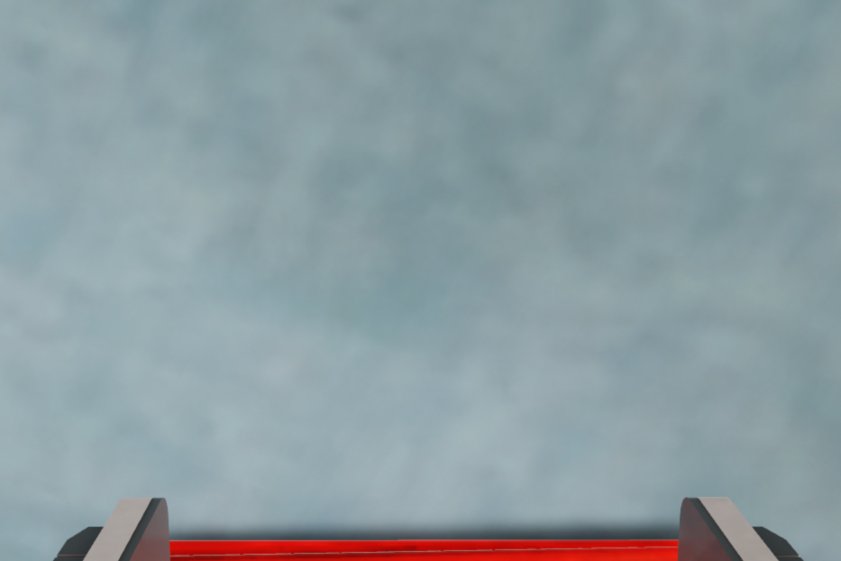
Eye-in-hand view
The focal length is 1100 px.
Determine whether the spot at pixel (658,379) is within 20 cm of the end-effector fingertips.
(A) Yes
(B) No
A

I want to know the distance between the gripper fingertips and the spot at pixel (82,63).
(A) 23 cm
(B) 14 cm
(C) 37 cm
B

